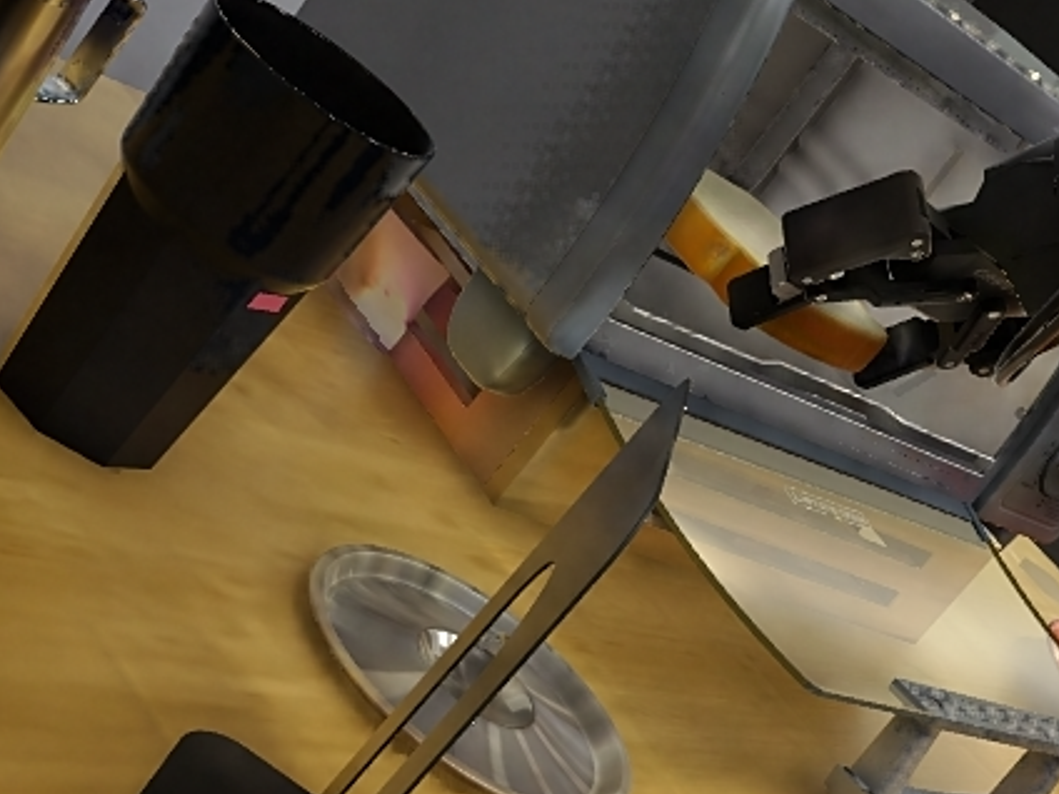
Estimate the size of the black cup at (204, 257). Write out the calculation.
Real size ~ 14.3 cm
Edges: (80, 453), (339, 47)
Size in pixels = sqrt((339 - 80)**2 + (453 - 47)**2) = 482 px
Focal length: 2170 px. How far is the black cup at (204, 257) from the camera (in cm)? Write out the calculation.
Distance = focal length * real size / size in pixels = 2170 * 14.3 / 482 = 64.4 cm
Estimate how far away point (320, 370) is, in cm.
80.8
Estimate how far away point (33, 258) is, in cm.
71.3
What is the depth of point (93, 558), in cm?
58.6
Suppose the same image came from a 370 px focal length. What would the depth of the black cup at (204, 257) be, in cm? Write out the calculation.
Distance = focal length * real size / size in pixels = 370 * 14.3 / 482 = 11.0 cm
